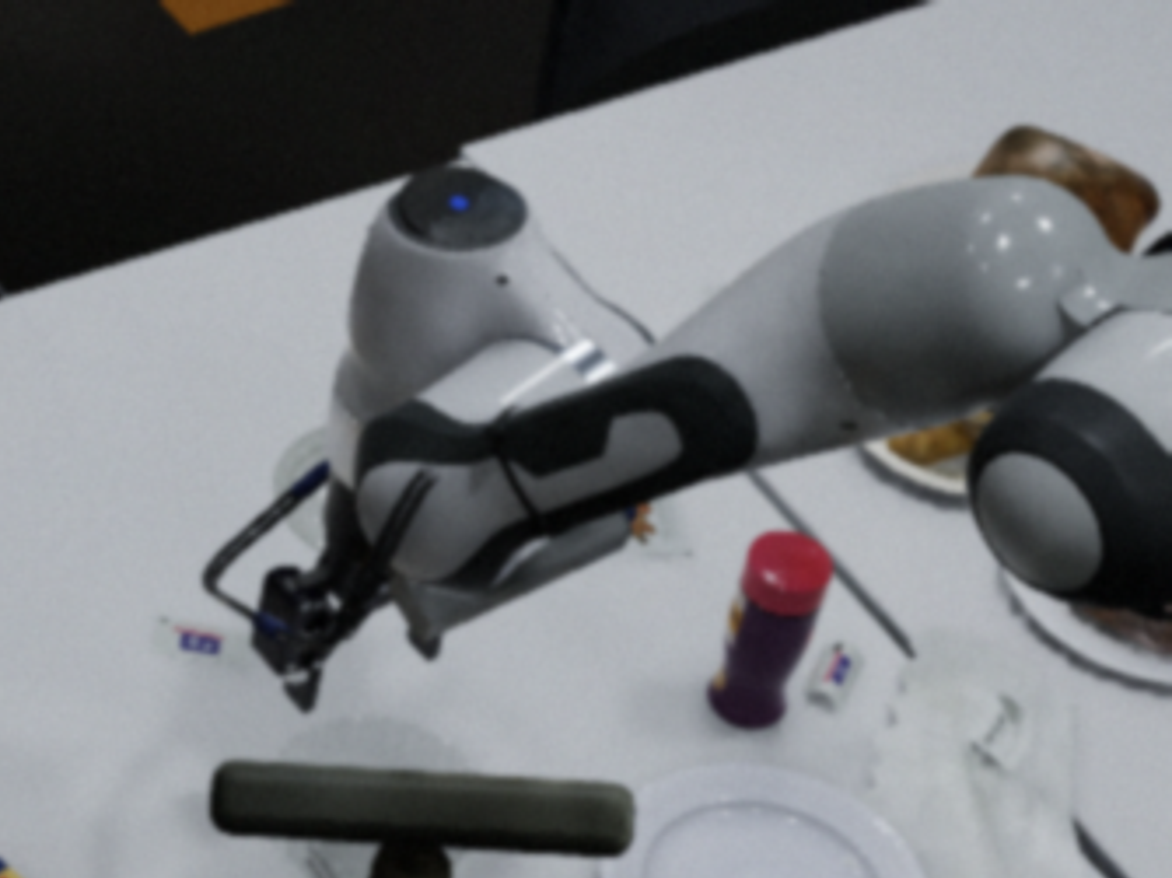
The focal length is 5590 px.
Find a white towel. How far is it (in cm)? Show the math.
Position in the image: (1026, 851)
Endpoints: (875, 783), (1073, 783)
Apparent size = 1073 - 875 = 198 px
Real size: about 12.0 cm
Depth = focal length * real size / apparent size = 5590 * 12.0 / 198 = 338.8 cm
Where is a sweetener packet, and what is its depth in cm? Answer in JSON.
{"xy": [1009, 736], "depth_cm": 324.4}
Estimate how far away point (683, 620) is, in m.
3.278
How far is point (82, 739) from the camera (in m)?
3.134
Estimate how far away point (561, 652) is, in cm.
324.3
